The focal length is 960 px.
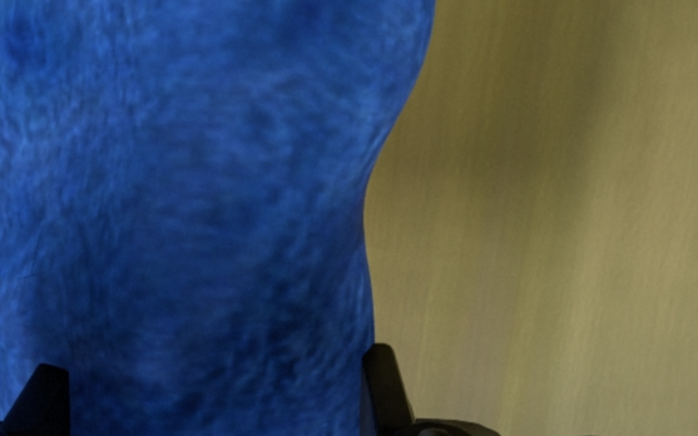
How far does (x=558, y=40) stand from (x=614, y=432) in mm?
126

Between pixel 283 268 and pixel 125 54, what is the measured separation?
0.132ft

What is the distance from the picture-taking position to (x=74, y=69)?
14.6 cm

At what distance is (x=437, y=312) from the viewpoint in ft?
1.137

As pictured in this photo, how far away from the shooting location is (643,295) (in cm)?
30.1

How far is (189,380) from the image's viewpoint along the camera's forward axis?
145 millimetres

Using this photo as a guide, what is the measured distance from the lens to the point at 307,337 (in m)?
0.150

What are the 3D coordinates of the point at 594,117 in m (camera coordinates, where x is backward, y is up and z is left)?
(-0.300, 0.031, -0.076)

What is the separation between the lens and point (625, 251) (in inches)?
11.88

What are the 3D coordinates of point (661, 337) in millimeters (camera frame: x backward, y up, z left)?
(-300, -36, -94)

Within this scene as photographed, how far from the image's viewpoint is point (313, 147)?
143 mm

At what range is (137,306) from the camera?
0.467ft

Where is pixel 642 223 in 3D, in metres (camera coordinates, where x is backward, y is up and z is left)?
(-0.297, -0.001, -0.089)

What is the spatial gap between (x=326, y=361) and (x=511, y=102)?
0.592 feet

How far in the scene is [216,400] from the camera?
147mm
